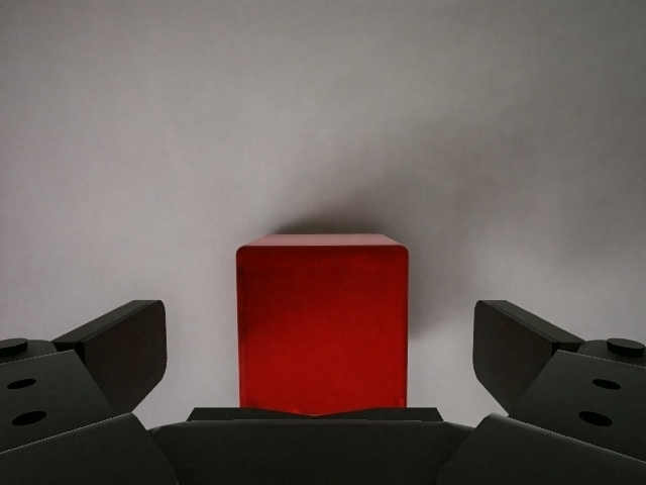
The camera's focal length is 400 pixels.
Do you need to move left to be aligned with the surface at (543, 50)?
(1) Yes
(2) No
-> 2
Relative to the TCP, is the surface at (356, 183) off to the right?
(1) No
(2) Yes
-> 2
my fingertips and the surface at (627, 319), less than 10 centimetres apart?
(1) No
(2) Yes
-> 1
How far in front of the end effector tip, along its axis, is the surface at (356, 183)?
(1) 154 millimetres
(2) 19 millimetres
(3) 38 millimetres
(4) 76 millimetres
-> 3
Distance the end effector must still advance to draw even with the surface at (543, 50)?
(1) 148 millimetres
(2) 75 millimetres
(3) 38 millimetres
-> 3
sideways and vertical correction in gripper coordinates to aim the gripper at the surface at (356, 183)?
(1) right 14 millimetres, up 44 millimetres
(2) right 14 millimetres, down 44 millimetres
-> 1
